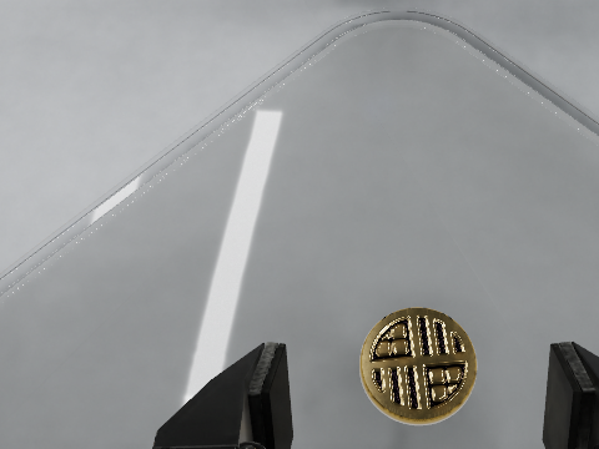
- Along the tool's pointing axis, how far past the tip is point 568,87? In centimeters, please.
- Around 13.6 cm to go.
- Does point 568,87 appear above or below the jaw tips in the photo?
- In the photo, point 568,87 is above the jaw tips.
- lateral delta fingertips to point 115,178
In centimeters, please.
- My estimate is 11.0 cm left.
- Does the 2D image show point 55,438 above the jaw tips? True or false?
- False.
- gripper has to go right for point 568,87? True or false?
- true
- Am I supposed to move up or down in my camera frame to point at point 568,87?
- Head up to aim at point 568,87.
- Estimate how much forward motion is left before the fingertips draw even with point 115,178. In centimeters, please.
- 10.6 cm.
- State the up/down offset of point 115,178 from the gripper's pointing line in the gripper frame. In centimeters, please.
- 2.4 cm up.
